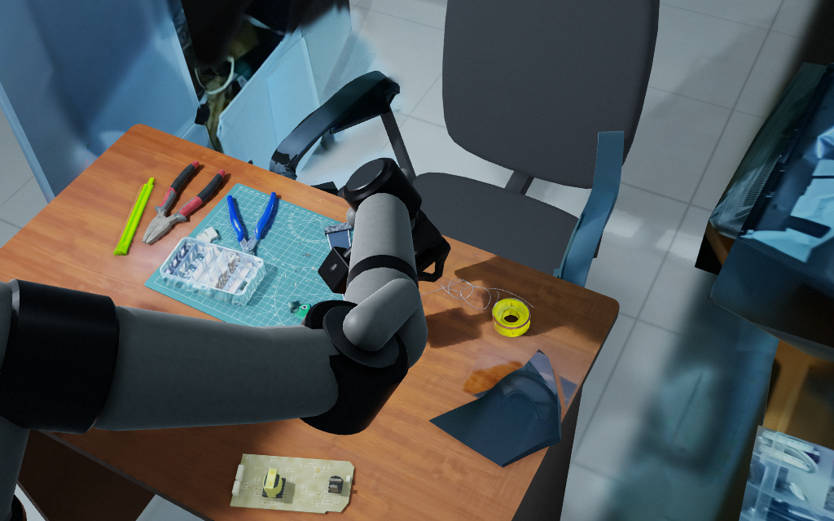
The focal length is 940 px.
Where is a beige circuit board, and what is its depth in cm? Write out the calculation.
Location: (261, 472)
Opposite edges: (236, 480), (350, 488)
Apparent size = √((350 − 236)² + (488 − 480)²) = 114 px
Physical size ≈ 13.3 cm
Distance from the camera = focal length × physical size ÷ apparent size = 940 × 13.3 ÷ 114 = 109.7 cm
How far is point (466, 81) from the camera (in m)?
1.745
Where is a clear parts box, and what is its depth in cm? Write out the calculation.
Location: (199, 273)
Opposite edges: (167, 257), (258, 284)
Apparent size = √((258 − 167)² + (284 − 257)²) = 95 px
Physical size ≈ 13.4 cm
Distance from the camera = focal length × physical size ÷ apparent size = 940 × 13.4 ÷ 95 = 132.6 cm
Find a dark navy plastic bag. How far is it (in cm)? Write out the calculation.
Location: (506, 426)
Opposite edges: (489, 390), (530, 454)
Apparent size = √((530 − 489)² + (454 − 390)²) = 76 px
Physical size ≈ 9.4 cm
Distance from the camera = focal length × physical size ÷ apparent size = 940 × 9.4 ÷ 76 = 116.3 cm
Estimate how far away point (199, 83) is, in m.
2.024
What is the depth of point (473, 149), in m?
1.828
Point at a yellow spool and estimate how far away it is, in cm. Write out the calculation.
Location: (509, 329)
Opposite edges: (511, 297), (511, 336)
Apparent size = 336 − 297 = 39 px
Physical size ≈ 5.2 cm
Distance from the camera = focal length × physical size ÷ apparent size = 940 × 5.2 ÷ 39 = 125.3 cm
